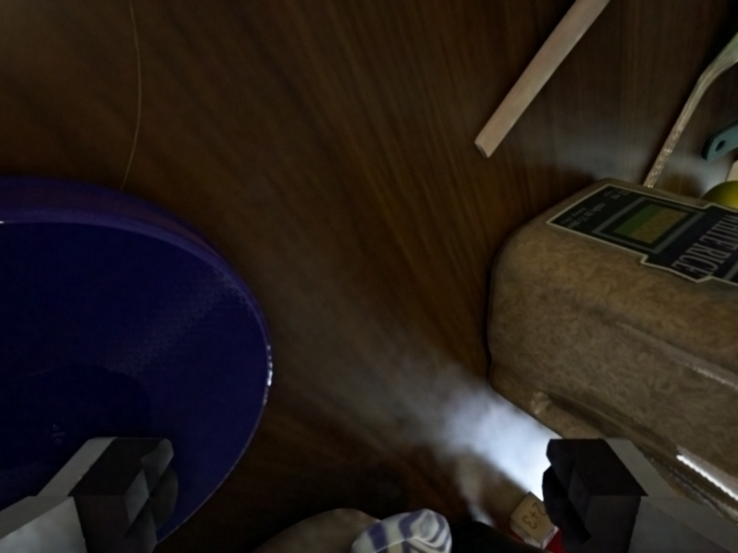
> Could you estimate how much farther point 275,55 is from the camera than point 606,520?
Looks like 23 millimeters.
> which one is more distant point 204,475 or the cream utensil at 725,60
The cream utensil at 725,60 is the more distant one.
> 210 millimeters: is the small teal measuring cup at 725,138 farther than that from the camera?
Yes
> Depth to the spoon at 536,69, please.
Looks like 152 millimeters.
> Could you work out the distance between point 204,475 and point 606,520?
Roughly 91 millimeters in a straight line.
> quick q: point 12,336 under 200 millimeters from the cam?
Yes
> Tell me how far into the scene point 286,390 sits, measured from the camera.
143 millimeters, roughly.
